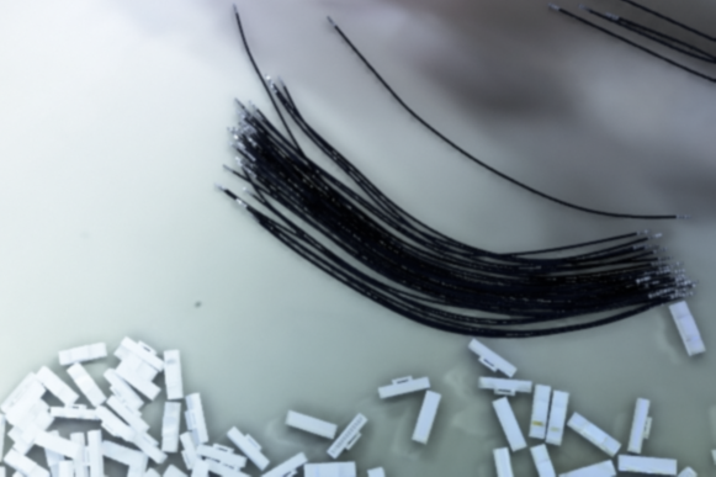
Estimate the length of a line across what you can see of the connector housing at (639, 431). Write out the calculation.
Physical size: about 2.8 cm
Opposite edges: (636, 452), (646, 399)
Apparent size = sqrt((646 - 636)^2 + (452 - 399)^2) = 54 px
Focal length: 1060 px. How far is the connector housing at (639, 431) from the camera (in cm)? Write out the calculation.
Depth = focal length * physical size / apparent size = 1060 * 2.8 / 54 = 55.0 cm
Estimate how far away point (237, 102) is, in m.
0.654
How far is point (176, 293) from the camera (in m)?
0.635
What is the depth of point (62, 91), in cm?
68.2
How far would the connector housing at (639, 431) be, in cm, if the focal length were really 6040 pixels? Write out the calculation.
Depth = focal length * physical size / apparent size = 6040 * 2.8 / 54 = 313.2 cm
